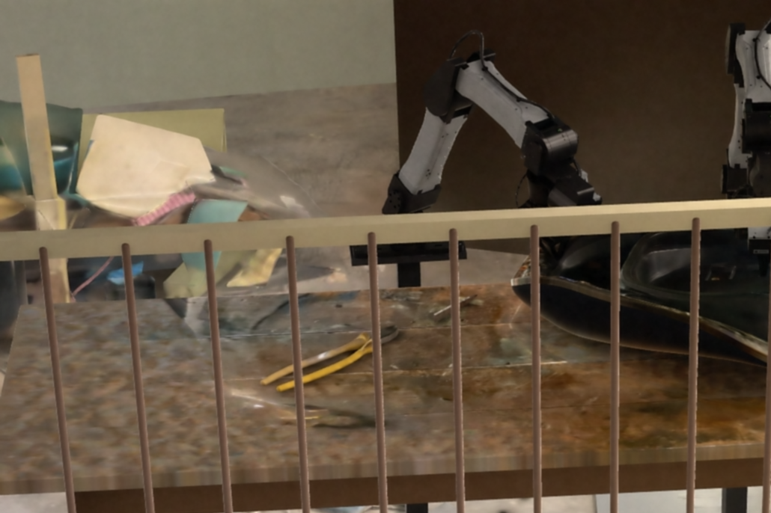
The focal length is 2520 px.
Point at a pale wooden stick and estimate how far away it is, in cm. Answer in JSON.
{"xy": [34, 91], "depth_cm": 586.6}
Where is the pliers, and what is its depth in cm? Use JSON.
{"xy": [353, 345], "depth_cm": 425.4}
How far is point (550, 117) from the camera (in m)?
4.185
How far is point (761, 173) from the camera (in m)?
4.112
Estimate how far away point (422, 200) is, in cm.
450.2
